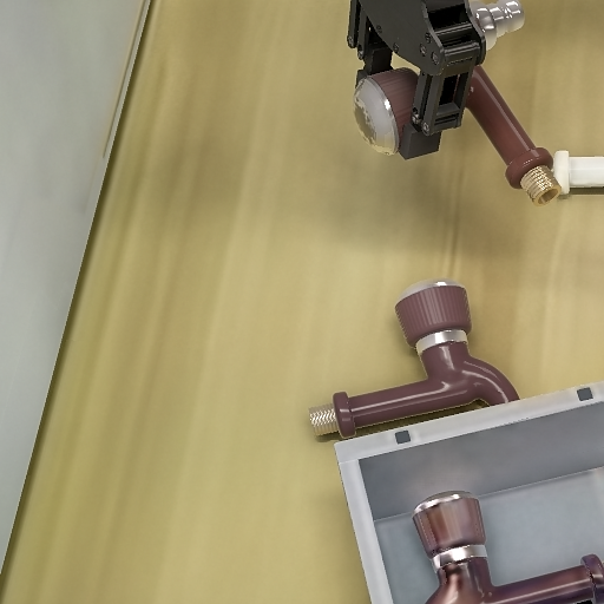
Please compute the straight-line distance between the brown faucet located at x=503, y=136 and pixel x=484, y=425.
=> About 0.142 m
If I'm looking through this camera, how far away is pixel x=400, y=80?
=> About 0.724 m
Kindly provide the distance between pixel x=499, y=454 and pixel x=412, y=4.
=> About 0.220 m
